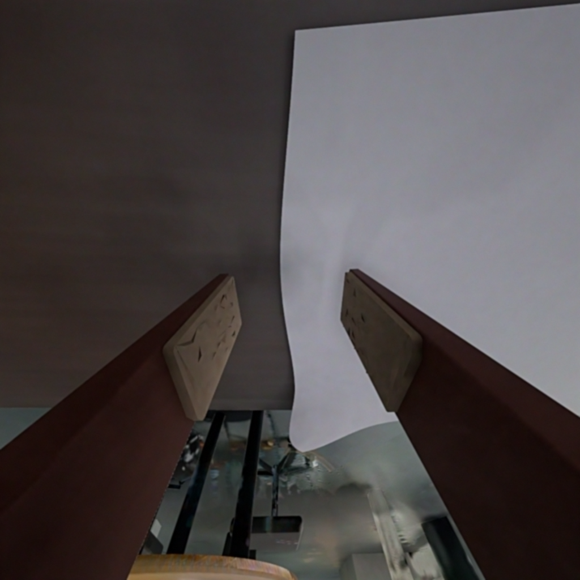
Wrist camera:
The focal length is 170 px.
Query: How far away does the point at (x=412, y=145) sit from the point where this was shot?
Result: 2.6 inches
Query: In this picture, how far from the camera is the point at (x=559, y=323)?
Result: 4.0 inches
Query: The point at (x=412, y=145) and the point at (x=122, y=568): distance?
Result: 4.8 inches
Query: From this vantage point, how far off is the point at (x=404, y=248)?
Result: 3.2 inches
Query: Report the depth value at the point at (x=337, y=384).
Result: 4.6 inches
